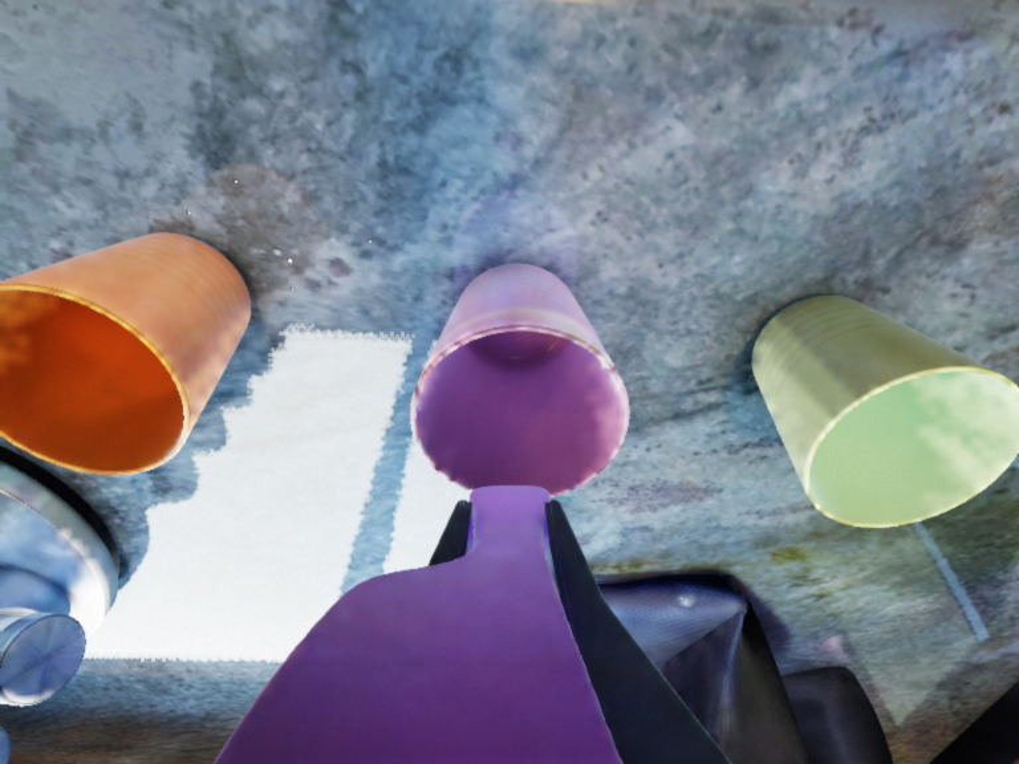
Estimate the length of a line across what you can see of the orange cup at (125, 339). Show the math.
Actual size ≈ 8.7 cm
Edge pixels: (125, 241), (125, 474)
Apparent size = 474 − 241 = 233 px
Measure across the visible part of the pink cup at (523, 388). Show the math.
Actual size ≈ 7.5 cm
Edge pixels: (435, 344), (623, 438)
Apparent size = √((623 − 435)² + (438 − 344)²) = 210 px
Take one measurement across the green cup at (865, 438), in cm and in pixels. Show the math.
Actual size ≈ 7.7 cm
Edge pixels: (826, 515), (920, 333)
Apparent size = √((920 − 826)² + (515 − 333)²) = 205 px
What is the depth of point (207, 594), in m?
0.378
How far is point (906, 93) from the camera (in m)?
0.208
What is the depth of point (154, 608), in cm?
38.6
